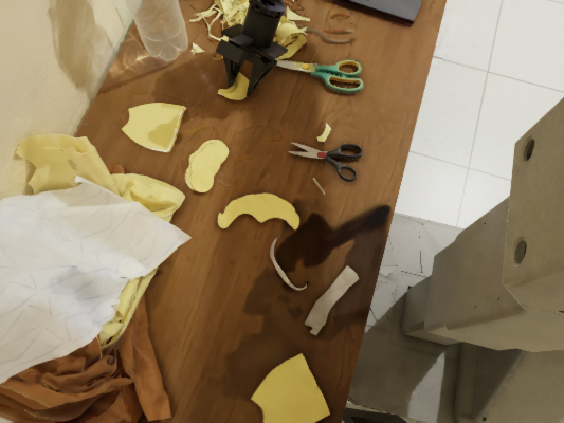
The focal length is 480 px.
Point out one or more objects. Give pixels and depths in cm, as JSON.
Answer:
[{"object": "yellow fabric", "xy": [64, 149], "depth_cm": 76.2}, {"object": "white sheet", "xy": [56, 251], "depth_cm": 66.9}, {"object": "bell shaped cutout", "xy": [142, 122], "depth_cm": 87.2}, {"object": "black handled scissors", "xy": [312, 151], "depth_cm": 85.8}]

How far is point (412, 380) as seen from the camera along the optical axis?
115.3cm

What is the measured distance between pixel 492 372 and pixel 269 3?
0.865 metres

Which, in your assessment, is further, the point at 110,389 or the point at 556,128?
the point at 110,389

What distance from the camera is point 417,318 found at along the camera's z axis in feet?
3.533

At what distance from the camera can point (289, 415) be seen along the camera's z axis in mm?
717

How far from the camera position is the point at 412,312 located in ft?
3.717

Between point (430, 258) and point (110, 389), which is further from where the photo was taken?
point (430, 258)

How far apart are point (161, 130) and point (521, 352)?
835 millimetres

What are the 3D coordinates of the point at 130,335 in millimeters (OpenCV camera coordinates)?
(-228, 187, 715)

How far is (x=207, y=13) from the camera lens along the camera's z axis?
956 mm

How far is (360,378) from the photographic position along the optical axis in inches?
45.29

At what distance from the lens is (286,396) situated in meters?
0.726

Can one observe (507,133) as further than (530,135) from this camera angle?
Yes

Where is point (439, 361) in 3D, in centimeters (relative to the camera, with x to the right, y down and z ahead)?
(38.3, 36.4, 116.9)

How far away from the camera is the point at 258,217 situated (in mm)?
814

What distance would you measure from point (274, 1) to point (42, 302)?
587 millimetres

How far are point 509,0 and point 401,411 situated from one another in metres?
1.585
